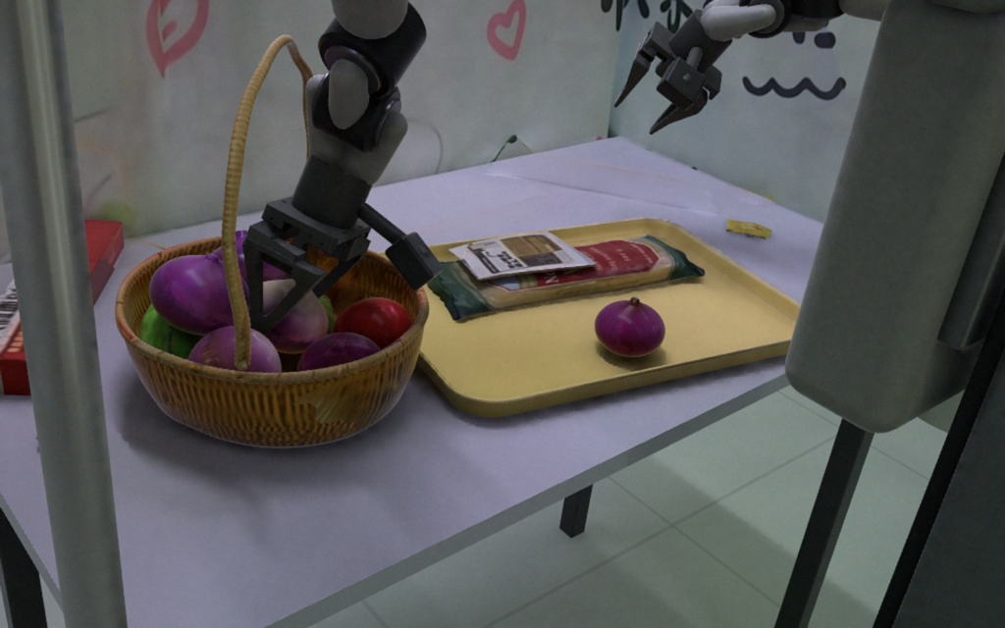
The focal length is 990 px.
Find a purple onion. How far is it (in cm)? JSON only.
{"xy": [615, 334], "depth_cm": 94.7}
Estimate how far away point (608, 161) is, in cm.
149.3
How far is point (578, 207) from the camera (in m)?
1.317
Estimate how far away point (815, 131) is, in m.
1.307
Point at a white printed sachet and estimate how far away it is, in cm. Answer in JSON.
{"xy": [501, 253], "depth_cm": 107.7}
